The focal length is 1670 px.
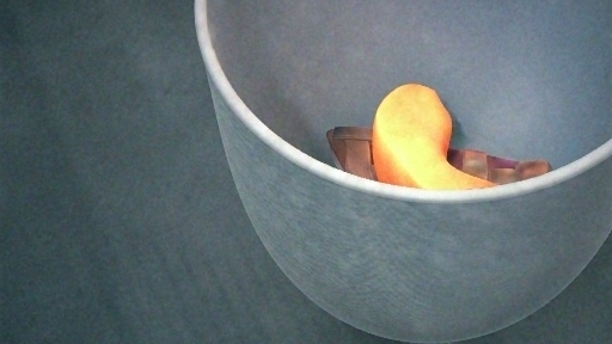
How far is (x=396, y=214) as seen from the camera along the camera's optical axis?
38.9cm

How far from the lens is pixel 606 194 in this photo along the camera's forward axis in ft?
1.341

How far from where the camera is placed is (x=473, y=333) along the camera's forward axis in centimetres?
45.4

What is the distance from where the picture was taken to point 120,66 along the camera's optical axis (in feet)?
1.969

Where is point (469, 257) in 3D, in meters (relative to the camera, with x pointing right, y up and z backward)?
(0.040, -0.021, -0.405)

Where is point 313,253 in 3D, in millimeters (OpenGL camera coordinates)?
(2, -21, -424)

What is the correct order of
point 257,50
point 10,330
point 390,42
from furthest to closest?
1. point 10,330
2. point 390,42
3. point 257,50

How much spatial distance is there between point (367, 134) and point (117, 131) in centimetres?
11.8

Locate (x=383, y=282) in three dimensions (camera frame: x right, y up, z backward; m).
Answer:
(0.019, -0.028, -0.421)

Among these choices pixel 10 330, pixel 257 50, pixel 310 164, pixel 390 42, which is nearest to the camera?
pixel 310 164

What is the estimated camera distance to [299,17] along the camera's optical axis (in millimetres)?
486

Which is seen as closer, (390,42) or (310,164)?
(310,164)

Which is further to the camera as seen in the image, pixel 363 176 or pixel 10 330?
pixel 10 330

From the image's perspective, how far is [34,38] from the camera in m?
0.610

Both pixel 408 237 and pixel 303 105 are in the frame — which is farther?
pixel 303 105

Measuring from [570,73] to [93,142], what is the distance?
0.584 ft

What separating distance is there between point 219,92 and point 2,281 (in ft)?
0.586

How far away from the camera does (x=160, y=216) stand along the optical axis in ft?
1.848

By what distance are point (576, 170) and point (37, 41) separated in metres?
0.279

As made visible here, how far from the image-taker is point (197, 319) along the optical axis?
54.1cm

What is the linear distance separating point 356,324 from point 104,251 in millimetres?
130

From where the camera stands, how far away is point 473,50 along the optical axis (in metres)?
0.509
